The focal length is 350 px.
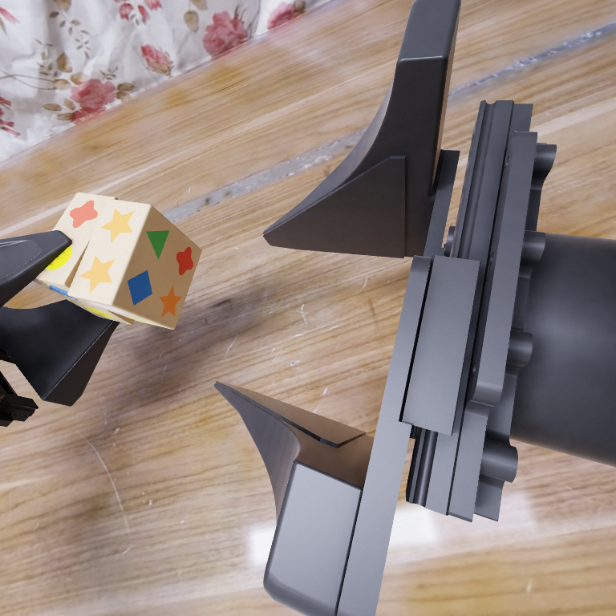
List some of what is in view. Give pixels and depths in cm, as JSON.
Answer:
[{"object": "puzzle cube", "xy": [131, 260], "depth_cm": 15.6}]

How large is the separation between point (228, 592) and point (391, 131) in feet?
0.962

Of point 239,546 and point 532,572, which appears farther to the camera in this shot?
point 239,546

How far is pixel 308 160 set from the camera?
378 millimetres

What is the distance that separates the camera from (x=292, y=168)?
1.249 feet

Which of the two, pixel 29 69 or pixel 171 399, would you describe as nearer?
pixel 171 399

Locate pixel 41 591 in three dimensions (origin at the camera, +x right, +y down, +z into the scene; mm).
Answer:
(-212, 225, 280)

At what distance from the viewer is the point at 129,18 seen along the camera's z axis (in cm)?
44.7

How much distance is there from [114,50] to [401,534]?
2.073ft

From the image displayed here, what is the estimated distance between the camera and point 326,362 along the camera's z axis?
0.284 meters

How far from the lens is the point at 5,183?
0.551 meters

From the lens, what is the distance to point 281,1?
475 millimetres

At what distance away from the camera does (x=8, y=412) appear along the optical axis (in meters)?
0.190

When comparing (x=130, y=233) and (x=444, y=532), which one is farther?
(x=444, y=532)

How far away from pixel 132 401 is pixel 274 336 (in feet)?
0.481

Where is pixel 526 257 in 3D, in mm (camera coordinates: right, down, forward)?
(41, -10, 66)

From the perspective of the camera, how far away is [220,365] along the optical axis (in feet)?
1.024

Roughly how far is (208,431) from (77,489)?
131 mm
